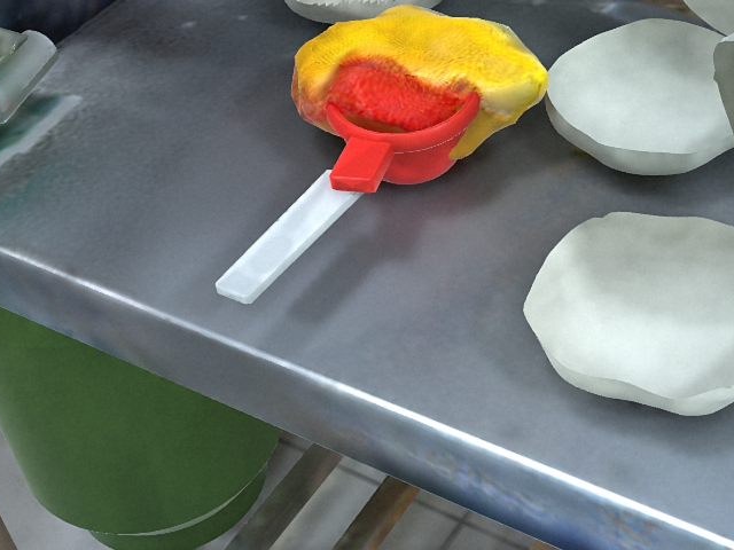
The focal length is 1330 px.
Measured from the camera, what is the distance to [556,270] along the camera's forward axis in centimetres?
41.2

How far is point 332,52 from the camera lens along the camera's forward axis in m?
0.466

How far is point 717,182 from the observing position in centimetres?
45.4

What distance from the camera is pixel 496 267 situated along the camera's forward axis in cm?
43.7

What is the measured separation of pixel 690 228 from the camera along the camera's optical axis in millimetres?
415

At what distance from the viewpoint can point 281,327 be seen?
0.430 metres

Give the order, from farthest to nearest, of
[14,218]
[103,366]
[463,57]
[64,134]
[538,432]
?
1. [103,366]
2. [64,134]
3. [14,218]
4. [463,57]
5. [538,432]

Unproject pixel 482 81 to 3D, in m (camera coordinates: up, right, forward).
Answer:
(0.066, 0.039, 0.454)

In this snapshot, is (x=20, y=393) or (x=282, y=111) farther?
(x=20, y=393)

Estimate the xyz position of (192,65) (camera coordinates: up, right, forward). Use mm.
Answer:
(86, -72, 550)

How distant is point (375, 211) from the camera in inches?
18.36

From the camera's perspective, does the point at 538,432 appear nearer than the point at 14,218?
Yes

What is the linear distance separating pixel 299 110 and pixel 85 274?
98mm

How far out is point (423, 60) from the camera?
454mm

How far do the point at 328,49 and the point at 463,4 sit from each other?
0.112 m

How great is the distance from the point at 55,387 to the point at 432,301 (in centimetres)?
82.7

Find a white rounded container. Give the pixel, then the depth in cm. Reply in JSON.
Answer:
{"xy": [731, 298], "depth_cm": 41.1}
